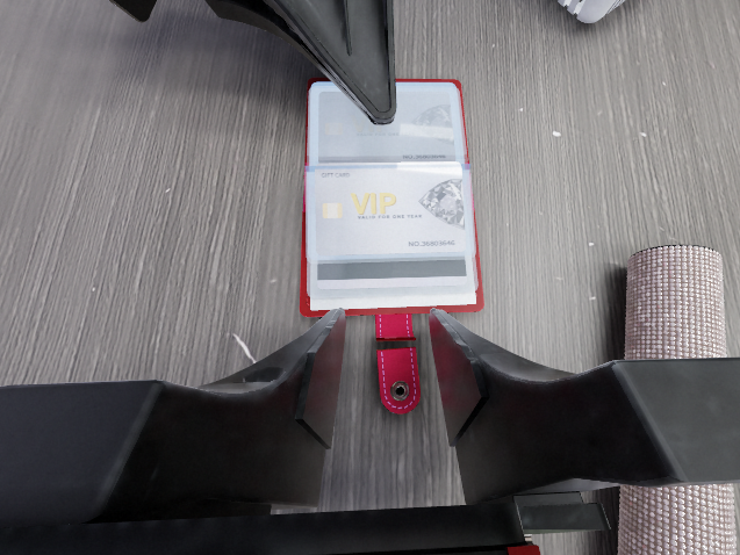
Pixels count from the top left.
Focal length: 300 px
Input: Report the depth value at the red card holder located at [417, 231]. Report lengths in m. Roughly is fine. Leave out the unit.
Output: 0.17
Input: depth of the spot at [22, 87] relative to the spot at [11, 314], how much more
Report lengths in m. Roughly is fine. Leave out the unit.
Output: 0.04
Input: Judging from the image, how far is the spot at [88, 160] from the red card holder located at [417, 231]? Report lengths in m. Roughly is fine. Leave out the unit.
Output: 0.21
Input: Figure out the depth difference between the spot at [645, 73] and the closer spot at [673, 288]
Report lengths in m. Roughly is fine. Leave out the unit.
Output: 0.07
